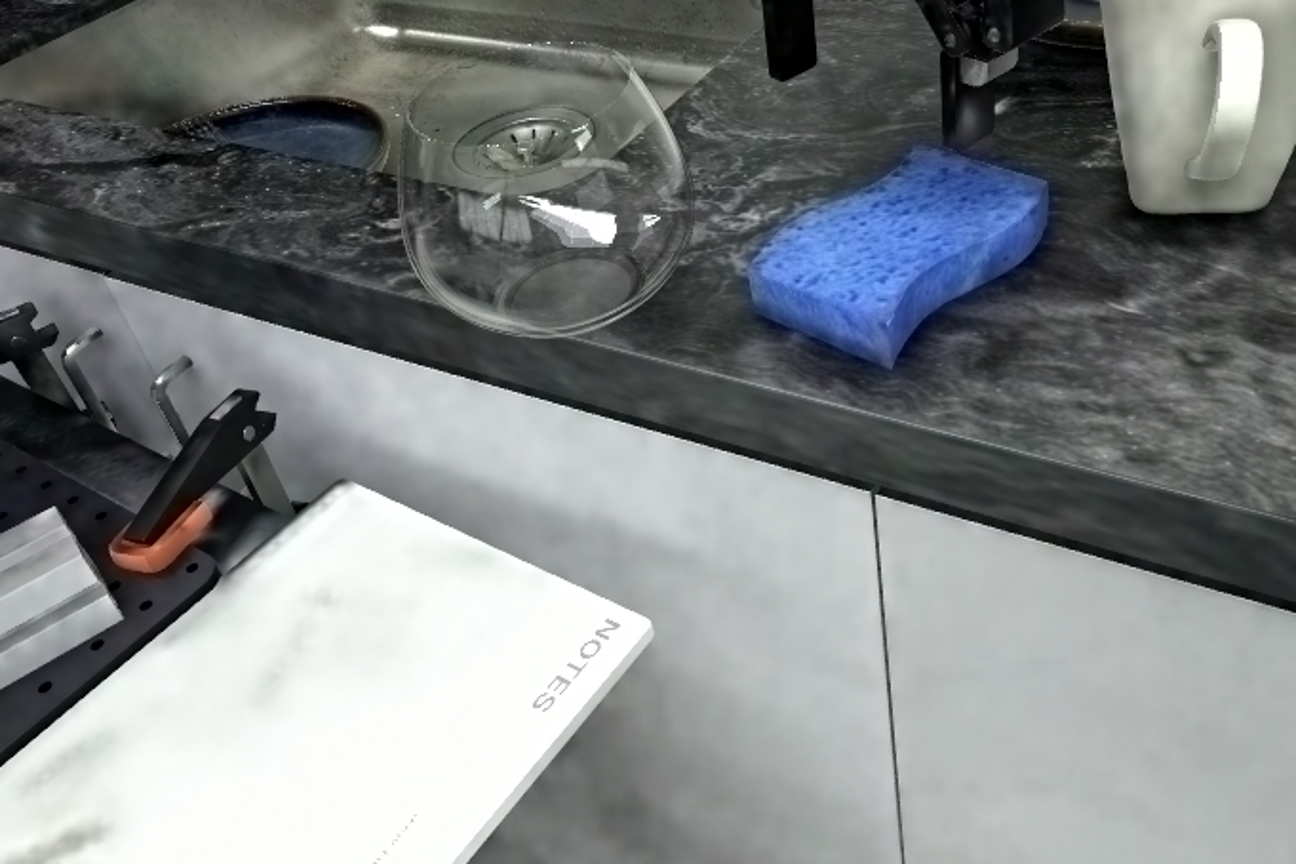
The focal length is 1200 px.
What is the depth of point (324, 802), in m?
0.469
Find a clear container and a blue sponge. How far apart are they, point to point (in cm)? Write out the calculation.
Clear container: at (566, 225), depth ≈ 44.1 cm
Blue sponge: at (918, 250), depth ≈ 47.7 cm
Gap in the image plane ≈ 13.4 cm
Depth gap = 47.7 - 44.1 = 3.6 cm
Straight-line distance = sqrt(gap in the image plane^2 + depth gap^2) = sqrt(13.4^2 + 3.6^2) = 13.9 cm
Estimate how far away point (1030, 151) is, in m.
0.576
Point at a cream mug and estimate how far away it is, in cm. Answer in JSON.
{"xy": [1226, 58], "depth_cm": 42.4}
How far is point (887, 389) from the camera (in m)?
0.450
